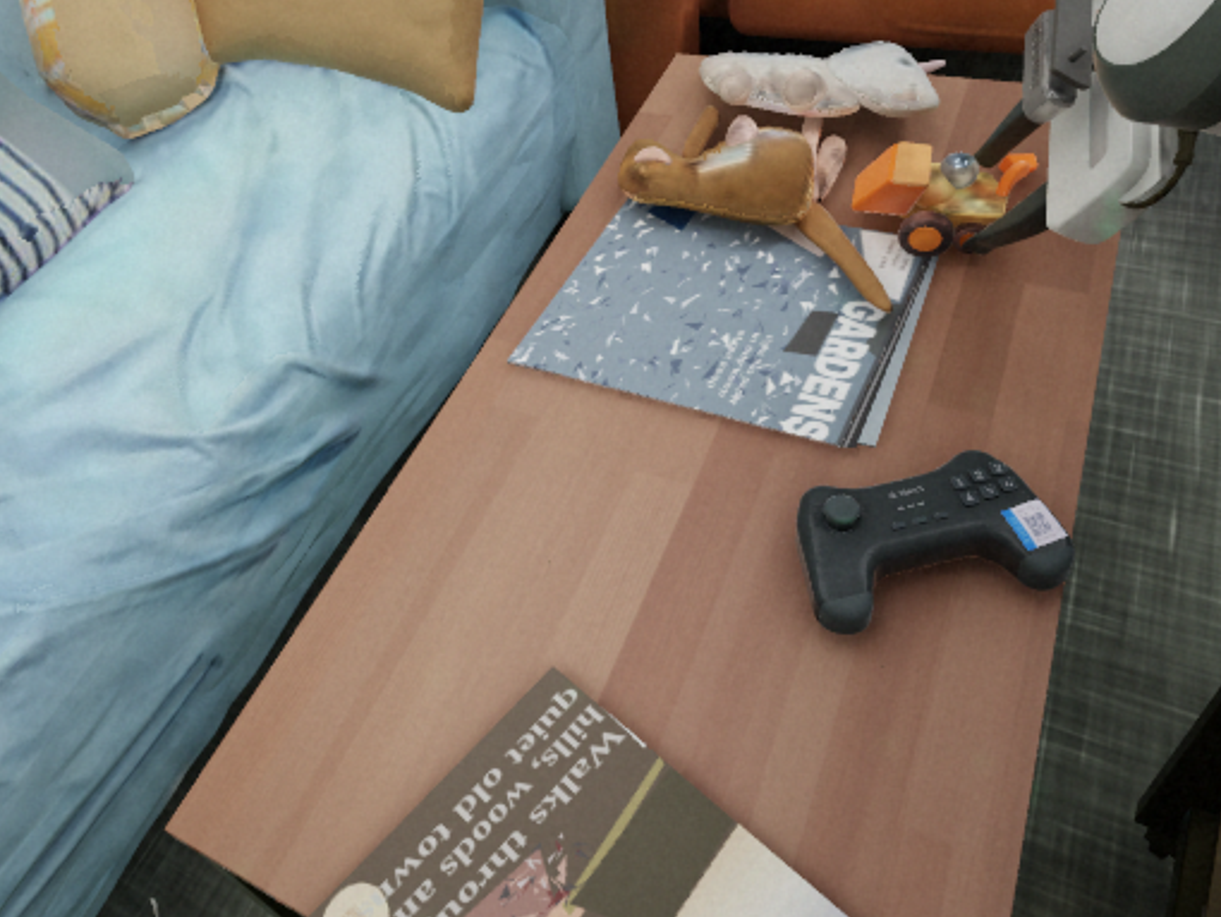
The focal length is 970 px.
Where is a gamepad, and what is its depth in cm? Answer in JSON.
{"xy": [884, 537], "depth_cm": 59.8}
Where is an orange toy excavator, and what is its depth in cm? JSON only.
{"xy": [930, 228], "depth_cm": 77.7}
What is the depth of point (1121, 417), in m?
1.213
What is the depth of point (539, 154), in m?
1.364
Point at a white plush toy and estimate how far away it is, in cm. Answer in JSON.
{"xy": [740, 75], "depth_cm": 91.3}
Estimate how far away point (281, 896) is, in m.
0.561
